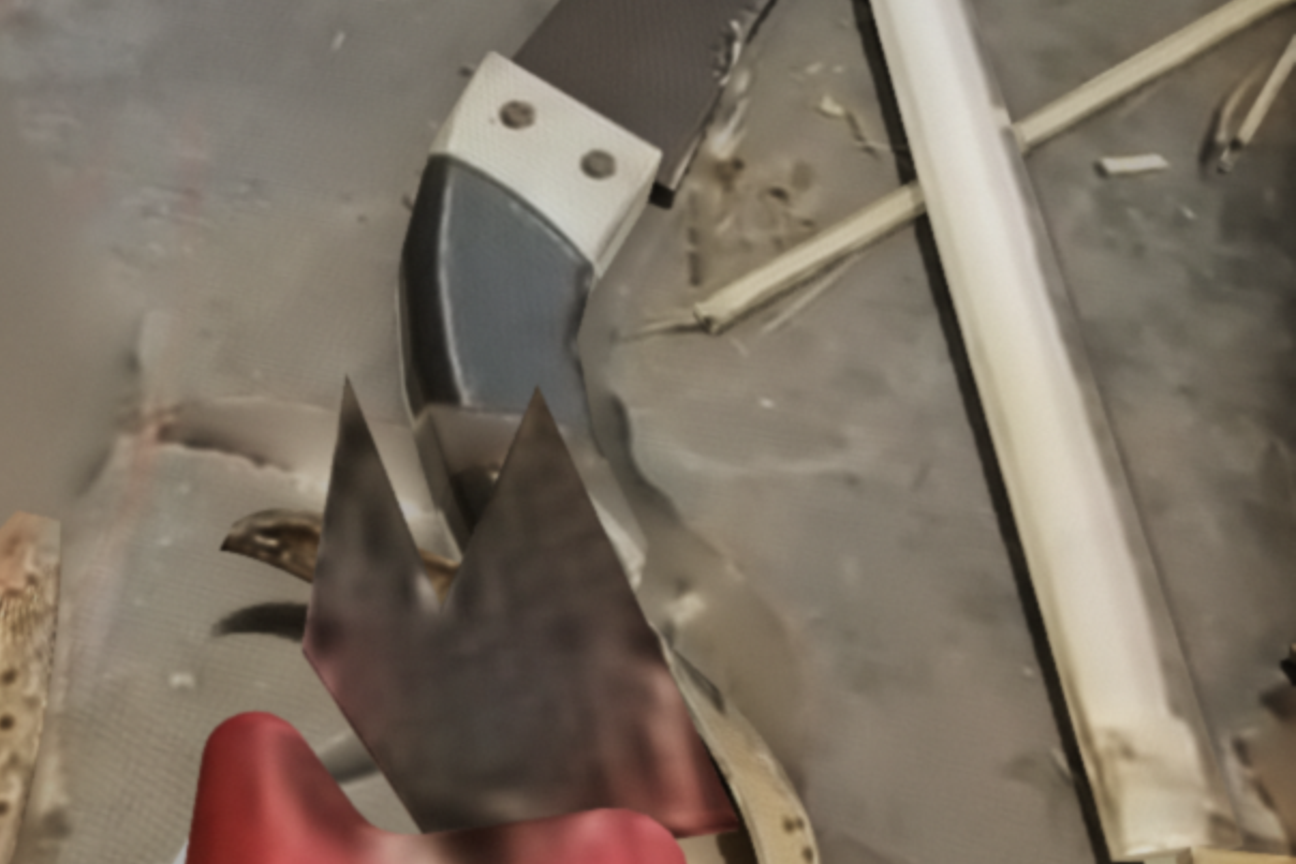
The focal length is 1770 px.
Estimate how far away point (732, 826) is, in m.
0.106
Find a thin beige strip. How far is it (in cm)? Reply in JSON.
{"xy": [1204, 37], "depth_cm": 51.7}
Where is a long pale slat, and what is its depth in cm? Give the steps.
Position in the image: (953, 97)
Opposite edges: (978, 396), (1087, 361)
Size in the image = sqrt((1087 - 978)^2 + (396 - 361)^2) = 114 px
Actual size ≈ 3.0 cm
Depth = focal length * actual size / size in the image = 1770 * 3.0 / 114 = 46.6 cm
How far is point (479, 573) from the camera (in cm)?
11.5
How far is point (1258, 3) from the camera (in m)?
0.524
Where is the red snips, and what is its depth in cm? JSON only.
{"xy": [584, 802], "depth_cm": 10.5}
